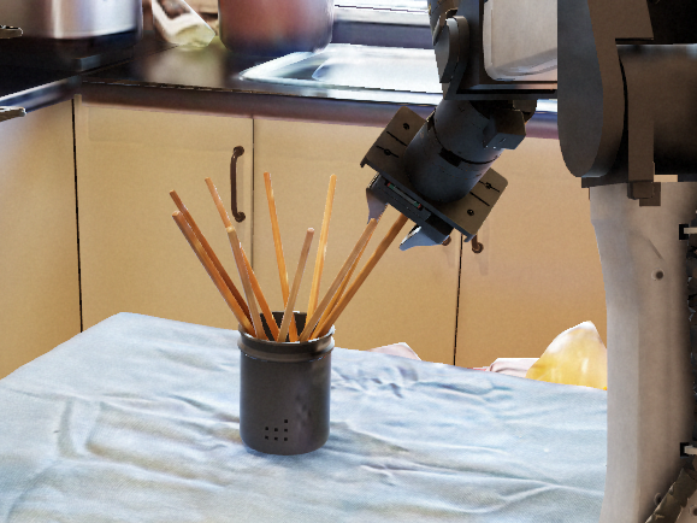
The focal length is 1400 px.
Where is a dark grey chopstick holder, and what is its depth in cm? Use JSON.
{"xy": [299, 375], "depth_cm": 114.3}
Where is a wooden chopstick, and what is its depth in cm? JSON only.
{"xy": [377, 253], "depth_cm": 112.5}
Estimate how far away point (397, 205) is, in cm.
104.7
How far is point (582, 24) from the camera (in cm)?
66.1
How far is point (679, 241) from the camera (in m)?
0.65
